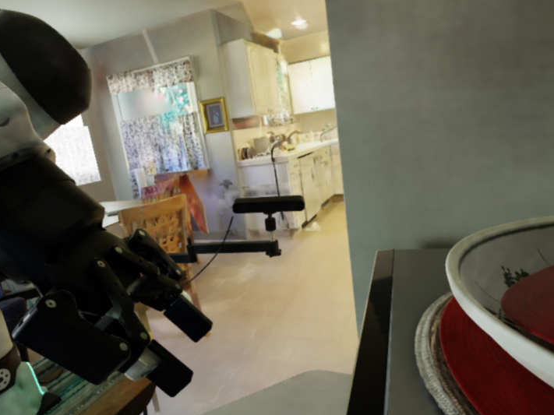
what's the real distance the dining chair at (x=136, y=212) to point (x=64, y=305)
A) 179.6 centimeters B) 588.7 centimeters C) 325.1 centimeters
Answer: A) 179.6 centimeters
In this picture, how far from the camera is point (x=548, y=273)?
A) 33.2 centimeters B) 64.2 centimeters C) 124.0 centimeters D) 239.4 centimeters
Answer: A) 33.2 centimeters
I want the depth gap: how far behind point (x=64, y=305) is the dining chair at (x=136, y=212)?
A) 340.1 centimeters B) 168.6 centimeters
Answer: B) 168.6 centimeters
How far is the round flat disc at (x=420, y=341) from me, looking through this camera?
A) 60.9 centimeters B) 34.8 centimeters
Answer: B) 34.8 centimeters
